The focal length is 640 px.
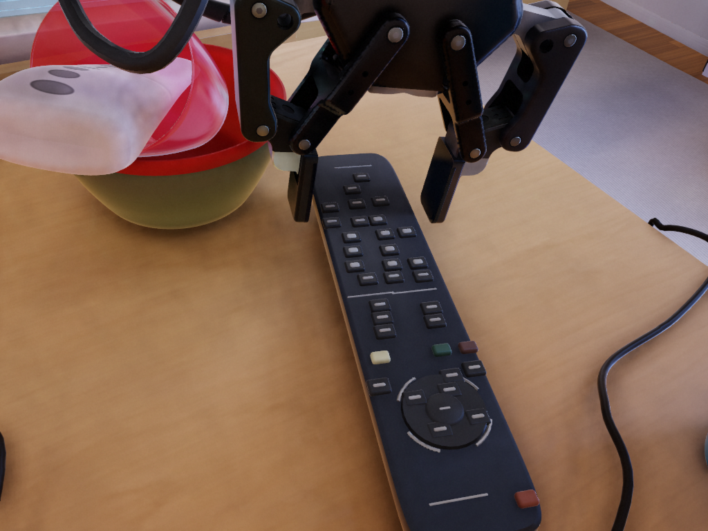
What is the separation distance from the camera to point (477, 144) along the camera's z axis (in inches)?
11.05

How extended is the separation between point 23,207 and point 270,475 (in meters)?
0.204

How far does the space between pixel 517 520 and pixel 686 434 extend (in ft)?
0.343

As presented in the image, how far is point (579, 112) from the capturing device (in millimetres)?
2049

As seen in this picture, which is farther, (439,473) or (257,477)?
(257,477)

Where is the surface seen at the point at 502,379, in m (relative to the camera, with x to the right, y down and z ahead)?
(0.064, 0.049, 0.274)

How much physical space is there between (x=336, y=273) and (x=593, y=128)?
1.912 meters

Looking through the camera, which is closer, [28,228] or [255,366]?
[255,366]

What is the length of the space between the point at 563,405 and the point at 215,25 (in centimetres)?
50.9

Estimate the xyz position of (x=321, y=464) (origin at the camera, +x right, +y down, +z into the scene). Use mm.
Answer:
(-12, 75, 239)

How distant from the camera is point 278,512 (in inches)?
8.85

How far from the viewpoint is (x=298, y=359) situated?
27.4 centimetres

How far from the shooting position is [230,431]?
247 millimetres

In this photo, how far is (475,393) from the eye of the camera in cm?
23.2

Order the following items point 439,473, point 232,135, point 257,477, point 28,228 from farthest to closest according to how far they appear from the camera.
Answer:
point 232,135
point 28,228
point 257,477
point 439,473

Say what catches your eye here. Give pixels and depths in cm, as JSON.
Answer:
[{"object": "bowl", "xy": [207, 205], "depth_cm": 31.0}, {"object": "black power cord", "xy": [606, 416], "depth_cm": 24.1}, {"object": "black remote control", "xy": [435, 384], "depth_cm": 23.4}]

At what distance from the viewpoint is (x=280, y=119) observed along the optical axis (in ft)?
0.842

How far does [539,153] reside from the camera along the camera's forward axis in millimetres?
406
